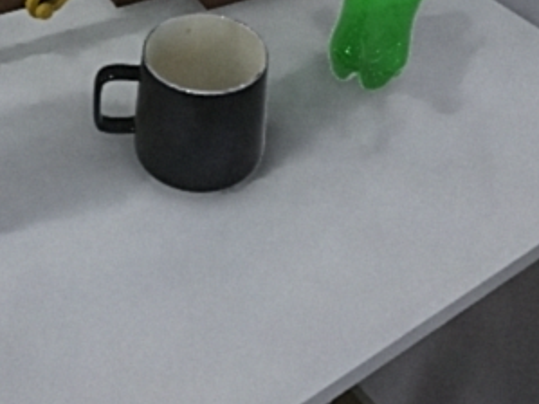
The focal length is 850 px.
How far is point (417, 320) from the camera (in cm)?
51.7
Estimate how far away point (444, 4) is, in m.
0.754
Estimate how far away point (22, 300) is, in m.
0.520
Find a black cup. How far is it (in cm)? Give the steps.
Pixel: (193, 136)
Opposite edges: (91, 103), (266, 103)
Size in pixels = 266 - 91 = 175 px
True size ≈ 11.6 cm
Depth = focal length × true size / size in pixels = 850 × 11.6 / 175 = 56.3 cm
